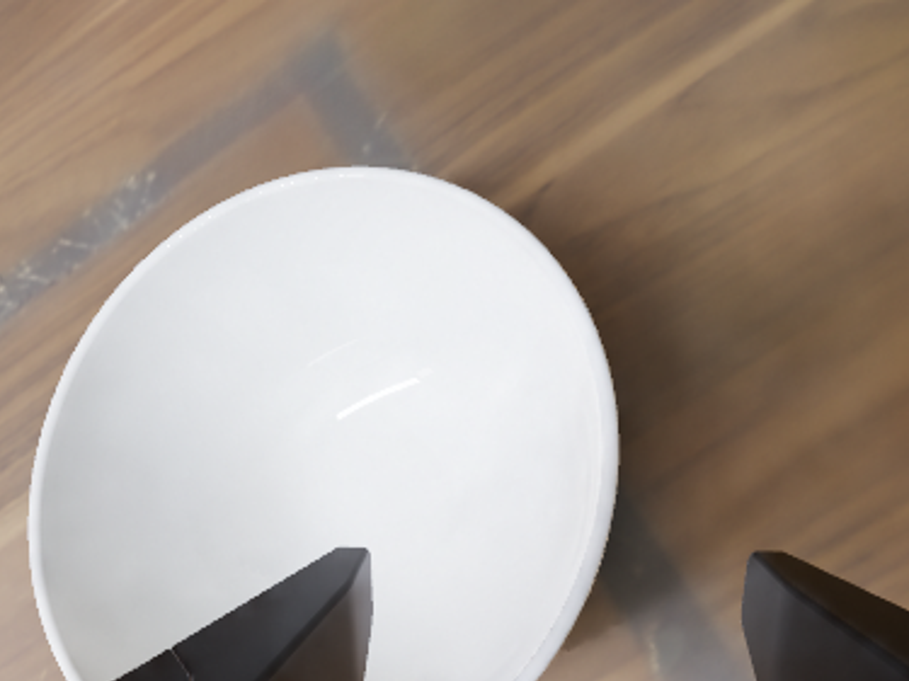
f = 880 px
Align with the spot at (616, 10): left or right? From the hand's current position, the spot at (616, 10) is to the right.
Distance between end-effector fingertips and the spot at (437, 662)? Distance from the claw tips to the spot at (437, 662) is estimated at 11.0 cm.
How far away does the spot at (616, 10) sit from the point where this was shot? The spot at (616, 10) lies at roughly 26.9 cm from the camera.
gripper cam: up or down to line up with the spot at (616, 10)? Judging by the wrist camera, the tool tip reaches alignment with the spot at (616, 10) by moving up.
